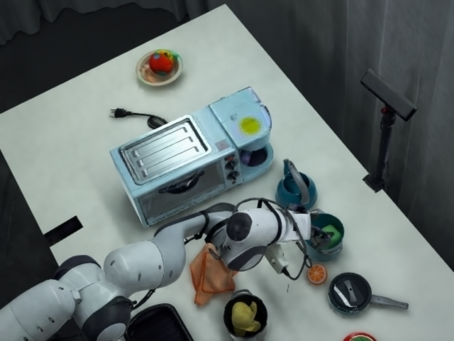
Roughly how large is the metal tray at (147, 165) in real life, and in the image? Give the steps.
Real size ≈ 23.1 cm
Edge pixels: (126, 167), (201, 132)
Apparent size = √((201 - 126)² + (167 - 132)²) = 83 px
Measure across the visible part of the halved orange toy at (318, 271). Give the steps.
Real size ≈ 5.7 cm
Edge pixels: (309, 281), (324, 267)
Apparent size = √((324 - 309)² + (281 - 267)²) = 21 px
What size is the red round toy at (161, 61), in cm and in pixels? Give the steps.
Real size ≈ 8.2 cm
Edge pixels: (152, 71), (170, 54)
Apparent size = √((170 - 152)² + (71 - 54)²) = 25 px
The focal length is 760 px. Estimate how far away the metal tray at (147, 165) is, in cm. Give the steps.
Depth = focal length · real size / apparent size = 760 · 23.1 / 83 = 211.5 cm
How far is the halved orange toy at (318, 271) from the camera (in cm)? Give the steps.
Depth = focal length · real size / apparent size = 760 · 5.7 / 21 = 206.3 cm
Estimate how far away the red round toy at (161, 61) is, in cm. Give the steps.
Depth = focal length · real size / apparent size = 760 · 8.2 / 25 = 249.3 cm
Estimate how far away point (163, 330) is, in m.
2.04
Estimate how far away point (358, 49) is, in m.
2.39
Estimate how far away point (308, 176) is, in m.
2.21
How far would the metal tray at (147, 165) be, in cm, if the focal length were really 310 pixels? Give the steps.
Depth = focal length · real size / apparent size = 310 · 23.1 / 83 = 86.3 cm
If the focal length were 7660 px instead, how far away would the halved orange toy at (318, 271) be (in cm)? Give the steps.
Depth = focal length · real size / apparent size = 7660 · 5.7 / 21 = 2079.1 cm
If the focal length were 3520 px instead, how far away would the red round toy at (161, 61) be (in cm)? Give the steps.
Depth = focal length · real size / apparent size = 3520 · 8.2 / 25 = 1154.6 cm
